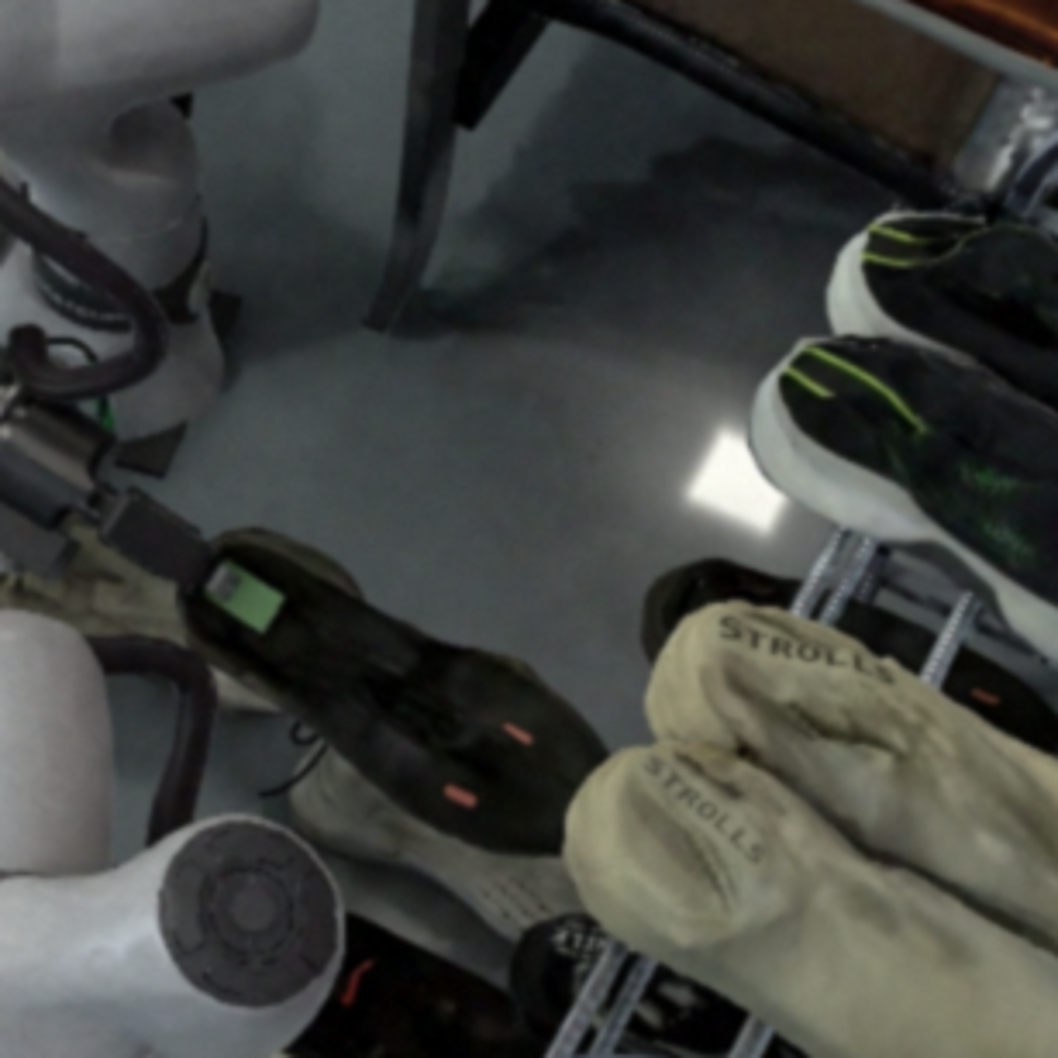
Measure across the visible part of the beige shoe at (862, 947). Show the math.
Physical size ≈ 8.3 cm
Edge pixels: (800, 1047), (909, 872)
Size in pixels = √((909 − 800)² + (1047 − 872)²) = 206 px
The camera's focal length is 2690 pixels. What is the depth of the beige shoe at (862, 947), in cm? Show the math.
Depth = focal length × physical size / size in pixels = 2690 × 8.3 / 206 = 108.4 cm
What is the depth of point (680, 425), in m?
1.924
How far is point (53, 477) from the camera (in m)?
1.453
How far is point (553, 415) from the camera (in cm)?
191.9
